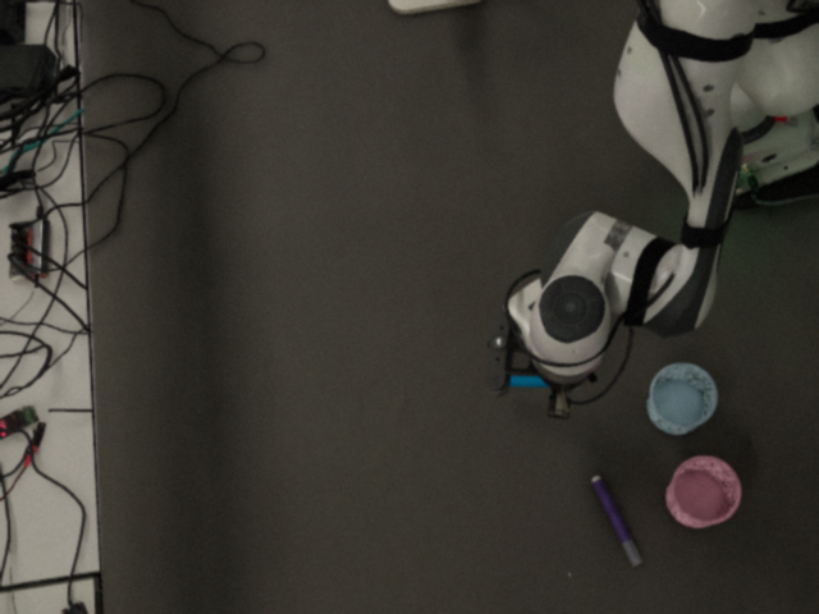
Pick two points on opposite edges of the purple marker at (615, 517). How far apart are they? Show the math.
Actual span: about 9.7 cm
Opposite edges: (595, 477), (626, 540)
Span in pixels = sqrt((626 - 595)^2 + (540 - 477)^2) = 70 px
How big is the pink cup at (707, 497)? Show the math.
Actual span: about 8.9 cm
Opposite edges: (678, 467), (728, 518)
Span in pixels = sqrt((728 - 678)^2 + (518 - 467)^2) = 71 px
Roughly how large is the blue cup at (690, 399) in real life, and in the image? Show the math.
Actual span: about 9.3 cm
Opposite edges: (647, 399), (717, 399)
Span in pixels = 717 - 647 = 70 px
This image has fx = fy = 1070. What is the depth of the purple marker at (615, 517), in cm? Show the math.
Depth = focal length * actual span / span in pixels = 1070 * 9.7 / 70 = 148.3 cm
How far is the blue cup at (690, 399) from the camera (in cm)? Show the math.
Depth = focal length * actual span / span in pixels = 1070 * 9.3 / 70 = 142.2 cm
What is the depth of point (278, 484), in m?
1.580
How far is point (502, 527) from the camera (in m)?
1.522
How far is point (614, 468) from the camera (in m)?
1.526
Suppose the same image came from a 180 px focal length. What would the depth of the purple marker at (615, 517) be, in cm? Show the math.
Depth = focal length * actual span / span in pixels = 180 * 9.7 / 70 = 24.9 cm
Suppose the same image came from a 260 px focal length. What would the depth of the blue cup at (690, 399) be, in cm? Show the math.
Depth = focal length * actual span / span in pixels = 260 * 9.3 / 70 = 34.5 cm
